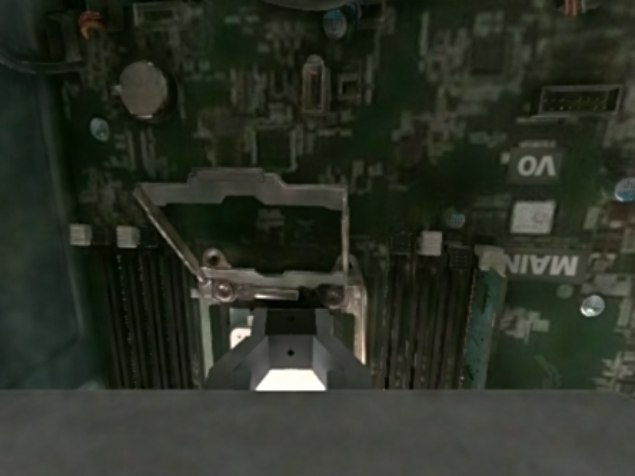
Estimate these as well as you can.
Prompt: distance from the green ram stick at 472,368 to the spot at pixel 208,150?
Options: 123 cm | 58 cm | 28 cm | 13 cm
Response: 13 cm

Prompt: Which is the more distant of the spot at pixel 9,338 and the spot at pixel 282,405?
Options: the spot at pixel 282,405 | the spot at pixel 9,338
Response: the spot at pixel 9,338

Prompt: Please report the distance between the lens and the green ram stick at 472,368.
Options: 7 cm | 14 cm
Response: 14 cm

Prompt: Is the spot at pixel 202,212 less than 20 cm from the camera?
Options: No | Yes
Response: Yes

